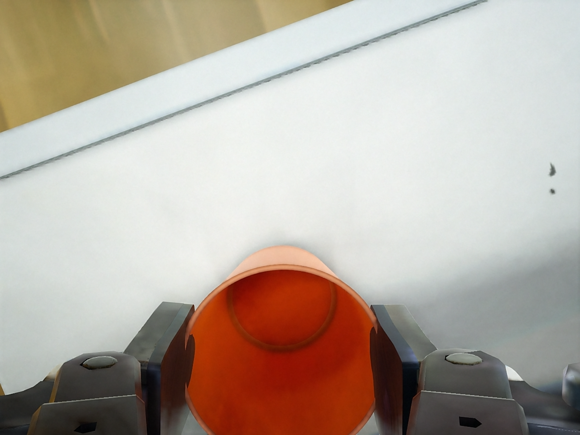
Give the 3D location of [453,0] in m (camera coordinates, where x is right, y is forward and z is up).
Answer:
(0.042, 0.167, 0.055)

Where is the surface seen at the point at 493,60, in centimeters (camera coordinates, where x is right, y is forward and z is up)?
(5.3, 17.2, 4.1)

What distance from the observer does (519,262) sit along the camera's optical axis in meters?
0.179

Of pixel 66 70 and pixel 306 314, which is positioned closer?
pixel 306 314

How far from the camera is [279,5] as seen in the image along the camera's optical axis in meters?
0.279

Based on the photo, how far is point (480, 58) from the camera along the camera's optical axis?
0.172 metres

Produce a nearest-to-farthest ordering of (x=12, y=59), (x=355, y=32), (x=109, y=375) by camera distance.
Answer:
1. (x=109, y=375)
2. (x=355, y=32)
3. (x=12, y=59)

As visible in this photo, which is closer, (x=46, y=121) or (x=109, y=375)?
(x=109, y=375)

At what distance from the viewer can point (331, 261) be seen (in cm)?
17.8

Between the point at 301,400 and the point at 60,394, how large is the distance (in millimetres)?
80

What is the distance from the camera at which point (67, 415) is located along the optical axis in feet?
0.223

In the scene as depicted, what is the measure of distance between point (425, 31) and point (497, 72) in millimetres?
22

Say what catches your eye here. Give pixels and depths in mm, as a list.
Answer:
- orange cup [277, 339]: 181 mm

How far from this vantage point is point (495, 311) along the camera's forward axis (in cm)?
18.1

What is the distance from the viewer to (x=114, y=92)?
0.172 metres

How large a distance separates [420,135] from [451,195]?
18mm

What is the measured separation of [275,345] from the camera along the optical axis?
0.181m

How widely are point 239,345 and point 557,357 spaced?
8.9cm
